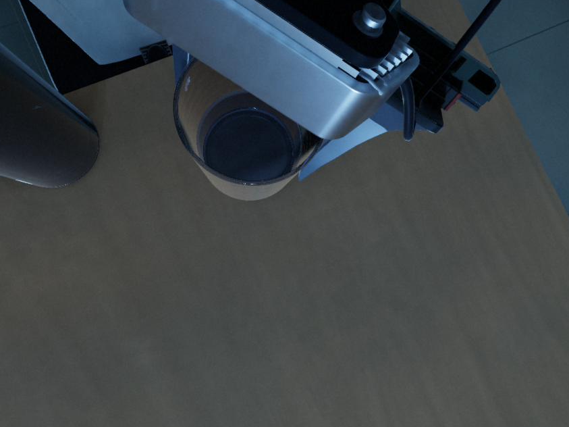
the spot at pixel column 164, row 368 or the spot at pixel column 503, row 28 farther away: the spot at pixel column 503, row 28
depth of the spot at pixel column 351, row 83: 3.0 inches
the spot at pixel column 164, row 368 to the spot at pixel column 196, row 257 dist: 3.3 inches
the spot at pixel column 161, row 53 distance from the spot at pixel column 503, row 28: 44.9 inches
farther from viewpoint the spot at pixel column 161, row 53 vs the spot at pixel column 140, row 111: the spot at pixel column 161, row 53
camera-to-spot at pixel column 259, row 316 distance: 11.3 inches
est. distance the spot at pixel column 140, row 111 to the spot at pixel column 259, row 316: 7.5 inches
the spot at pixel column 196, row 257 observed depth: 11.2 inches
